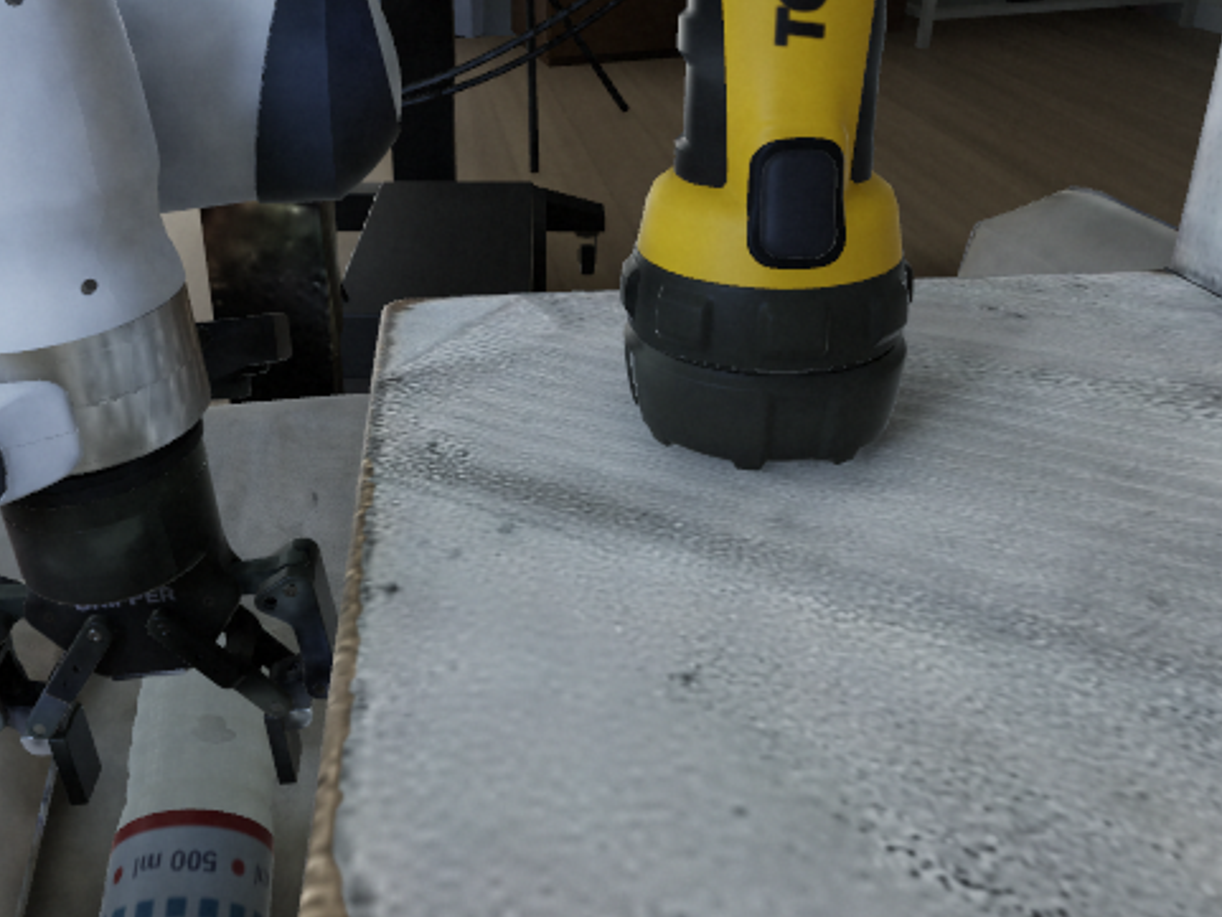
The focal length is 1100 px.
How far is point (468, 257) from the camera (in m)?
1.446
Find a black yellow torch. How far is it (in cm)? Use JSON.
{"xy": [732, 262], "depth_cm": 23.8}
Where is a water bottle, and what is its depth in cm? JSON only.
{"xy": [184, 908], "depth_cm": 40.3}
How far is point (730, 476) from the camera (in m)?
0.250
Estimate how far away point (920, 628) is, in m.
0.197
